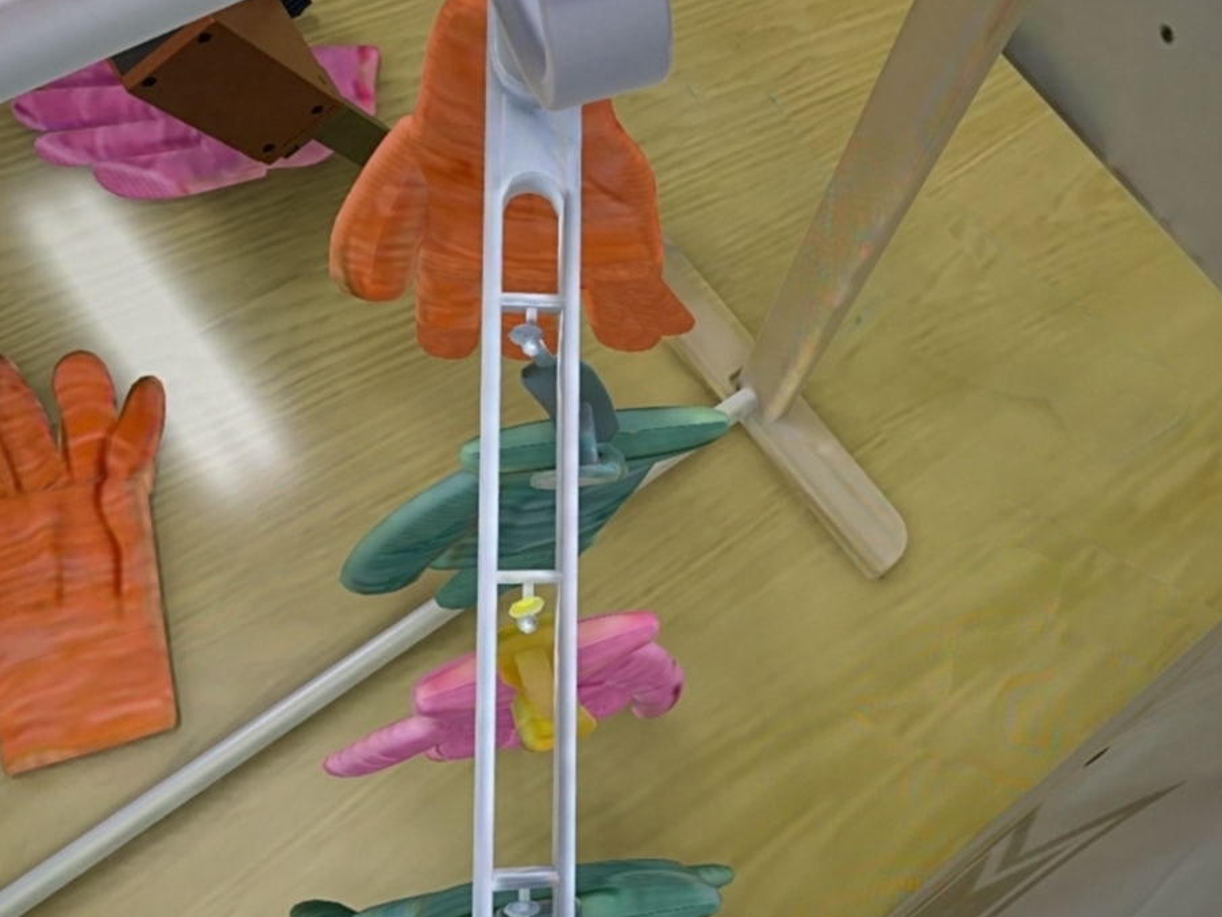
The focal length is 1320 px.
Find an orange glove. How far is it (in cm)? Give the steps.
Location: (37, 632)
Opposite edges: (42, 407), (53, 762)
Apparent span = √((53 - 42)² + (762 - 407)²) = 355 px
True span ≈ 15.4 cm
Distance from the camera = focal length × true span / apparent span = 1320 × 15.4 / 355 = 57.3 cm
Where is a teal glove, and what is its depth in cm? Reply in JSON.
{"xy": [678, 904], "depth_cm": 31.6}
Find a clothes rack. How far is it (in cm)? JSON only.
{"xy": [871, 191], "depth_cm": 45.5}
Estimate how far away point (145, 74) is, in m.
0.48
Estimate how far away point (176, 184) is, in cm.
63.2
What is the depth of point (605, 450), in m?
0.31
